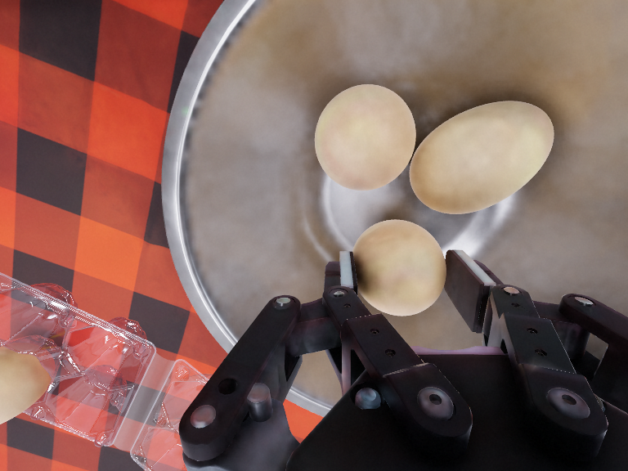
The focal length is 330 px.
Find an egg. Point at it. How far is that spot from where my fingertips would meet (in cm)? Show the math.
Where the fingertips would meet: at (396, 266), depth ≈ 16.8 cm
Egg: at (402, 253), depth ≈ 14.2 cm
Forward = object depth − fingertip depth = 14.2 − 16.8 = -2.6 cm
Right of the fingertips ≈ -0.4 cm
Down from the fingertips ≈ -0.8 cm
Total distance = √(forward² + right² + down²) = √((-2.6)² + (-0.4)² + (-0.8)²) = 2.7 cm
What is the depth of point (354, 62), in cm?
14.7
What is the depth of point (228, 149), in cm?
13.2
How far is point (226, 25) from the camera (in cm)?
9.7
